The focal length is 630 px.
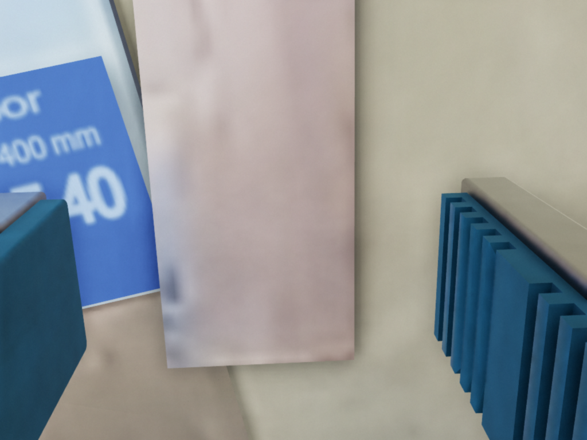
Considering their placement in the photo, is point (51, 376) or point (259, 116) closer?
point (51, 376)

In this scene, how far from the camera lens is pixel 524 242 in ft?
0.205

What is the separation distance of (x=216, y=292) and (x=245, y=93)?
0.033 meters

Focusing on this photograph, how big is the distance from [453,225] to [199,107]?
0.043 m

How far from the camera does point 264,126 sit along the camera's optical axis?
9.7 cm

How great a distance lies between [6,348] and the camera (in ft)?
0.198

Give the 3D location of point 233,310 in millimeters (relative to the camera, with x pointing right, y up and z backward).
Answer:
(-10, -15, -106)

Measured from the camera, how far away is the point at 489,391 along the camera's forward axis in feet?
0.212

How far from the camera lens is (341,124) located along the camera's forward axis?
0.321 feet

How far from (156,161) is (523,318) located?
6.2 cm

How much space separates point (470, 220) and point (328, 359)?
0.047 metres

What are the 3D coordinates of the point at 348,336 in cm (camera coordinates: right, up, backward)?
(0.9, -2.0, -10.8)

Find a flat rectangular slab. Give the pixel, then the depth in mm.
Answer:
(223, 265), 104 mm

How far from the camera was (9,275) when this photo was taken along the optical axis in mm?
62

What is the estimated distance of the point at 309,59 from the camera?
0.095 m

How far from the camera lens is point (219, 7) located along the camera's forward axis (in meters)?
0.092

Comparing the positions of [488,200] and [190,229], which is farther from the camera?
[190,229]
